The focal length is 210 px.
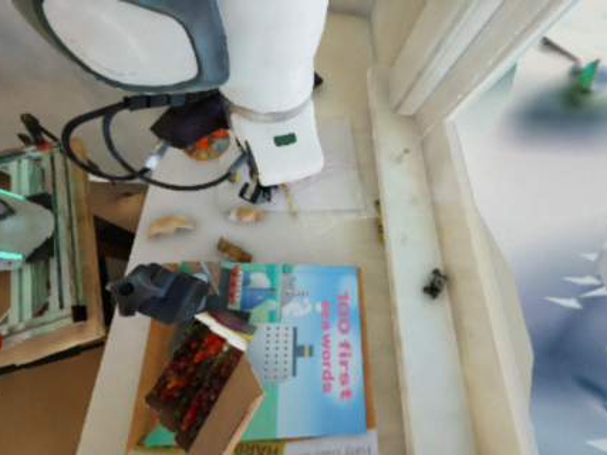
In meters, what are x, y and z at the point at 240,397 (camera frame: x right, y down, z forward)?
(-0.040, 0.106, 0.133)

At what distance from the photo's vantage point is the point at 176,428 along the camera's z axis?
15.8 cm

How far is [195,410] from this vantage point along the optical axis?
16.0cm

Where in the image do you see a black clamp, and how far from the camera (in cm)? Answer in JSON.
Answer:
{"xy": [151, 299], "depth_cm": 21.1}

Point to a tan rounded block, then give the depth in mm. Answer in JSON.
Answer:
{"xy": [158, 223], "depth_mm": 343}

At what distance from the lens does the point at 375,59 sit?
1.831 ft

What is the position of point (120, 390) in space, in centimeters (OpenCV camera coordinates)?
(-25.6, 22.5, 29.1)

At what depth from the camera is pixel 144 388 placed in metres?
0.253

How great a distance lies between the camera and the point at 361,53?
57.5cm

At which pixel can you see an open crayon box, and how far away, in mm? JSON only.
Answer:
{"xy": [236, 400], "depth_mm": 135}

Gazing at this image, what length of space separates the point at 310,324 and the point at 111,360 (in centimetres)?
29.0

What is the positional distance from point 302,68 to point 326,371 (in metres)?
0.331

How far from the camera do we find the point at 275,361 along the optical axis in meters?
0.275

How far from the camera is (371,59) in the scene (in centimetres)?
57.3

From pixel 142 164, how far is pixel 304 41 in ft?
5.190

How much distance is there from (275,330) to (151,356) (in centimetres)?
15.6

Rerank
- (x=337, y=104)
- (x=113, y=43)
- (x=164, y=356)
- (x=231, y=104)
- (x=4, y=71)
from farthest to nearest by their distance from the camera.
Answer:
1. (x=4, y=71)
2. (x=337, y=104)
3. (x=164, y=356)
4. (x=231, y=104)
5. (x=113, y=43)

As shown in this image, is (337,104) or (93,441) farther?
(337,104)

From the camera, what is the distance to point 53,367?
1.111 m

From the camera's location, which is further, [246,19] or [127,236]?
[127,236]
